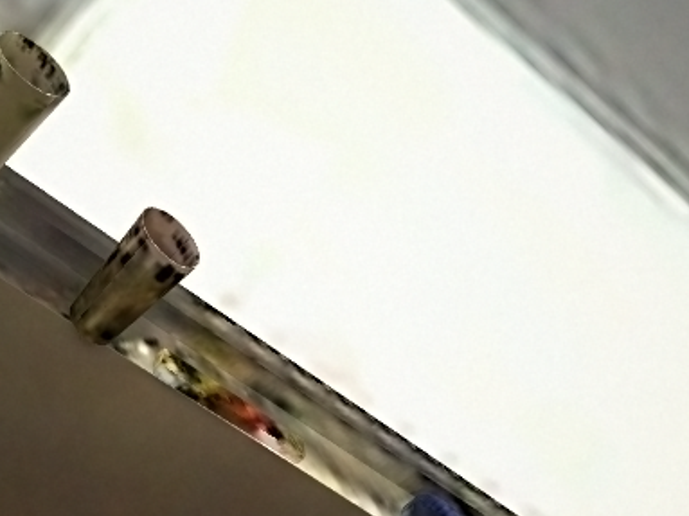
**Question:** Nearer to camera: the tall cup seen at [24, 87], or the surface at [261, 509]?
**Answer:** Closer: the tall cup seen at [24, 87]

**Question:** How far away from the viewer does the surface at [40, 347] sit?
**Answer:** Its depth is about 89.3 centimetres.

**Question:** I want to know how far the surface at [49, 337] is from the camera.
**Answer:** The surface at [49, 337] sits about 88.7 centimetres away.

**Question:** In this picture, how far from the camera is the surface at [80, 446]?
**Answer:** 96.3 centimetres, roughly.

